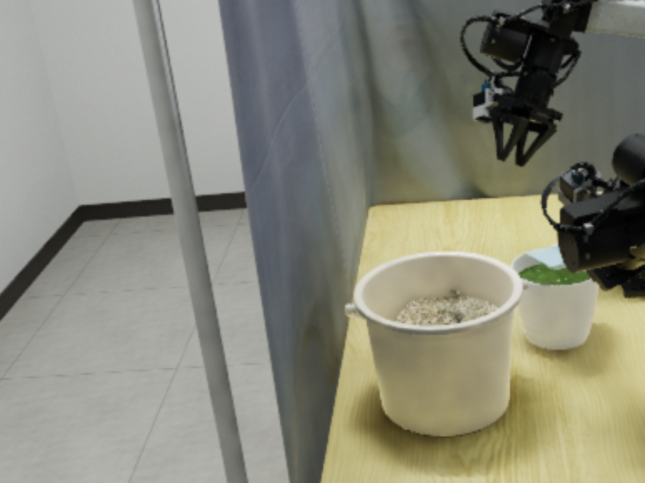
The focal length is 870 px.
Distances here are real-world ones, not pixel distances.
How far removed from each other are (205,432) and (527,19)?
1594 millimetres

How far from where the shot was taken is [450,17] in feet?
5.693

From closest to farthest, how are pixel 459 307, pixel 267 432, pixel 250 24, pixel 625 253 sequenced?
pixel 625 253 < pixel 250 24 < pixel 459 307 < pixel 267 432

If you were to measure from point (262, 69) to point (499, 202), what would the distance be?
935mm

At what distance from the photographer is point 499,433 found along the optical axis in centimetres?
114.3

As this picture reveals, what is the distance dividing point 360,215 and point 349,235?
0.195 m

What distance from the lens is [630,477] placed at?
1039mm

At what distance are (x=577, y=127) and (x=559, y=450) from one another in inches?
35.54

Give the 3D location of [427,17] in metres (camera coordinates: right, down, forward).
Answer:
(0.210, -0.449, 1.736)

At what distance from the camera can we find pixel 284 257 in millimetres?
1088

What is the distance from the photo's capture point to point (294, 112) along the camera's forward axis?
1220mm

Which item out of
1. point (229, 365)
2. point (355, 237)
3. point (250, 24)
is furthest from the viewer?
point (229, 365)

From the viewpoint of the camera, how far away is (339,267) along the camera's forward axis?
1416 mm

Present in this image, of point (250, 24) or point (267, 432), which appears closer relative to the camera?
point (250, 24)

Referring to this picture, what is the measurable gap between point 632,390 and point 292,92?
2.051ft

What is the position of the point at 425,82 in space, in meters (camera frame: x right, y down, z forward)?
(0.214, -0.329, 1.793)

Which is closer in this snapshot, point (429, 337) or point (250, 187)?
point (250, 187)

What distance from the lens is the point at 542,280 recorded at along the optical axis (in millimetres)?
1320

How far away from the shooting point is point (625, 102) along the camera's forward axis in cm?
178.1

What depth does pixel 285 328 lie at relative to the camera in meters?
1.066

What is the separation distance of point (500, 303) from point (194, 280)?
532 millimetres

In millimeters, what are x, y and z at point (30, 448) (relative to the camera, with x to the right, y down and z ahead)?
(-840, 597, 2522)

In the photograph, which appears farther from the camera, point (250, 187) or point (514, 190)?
point (514, 190)
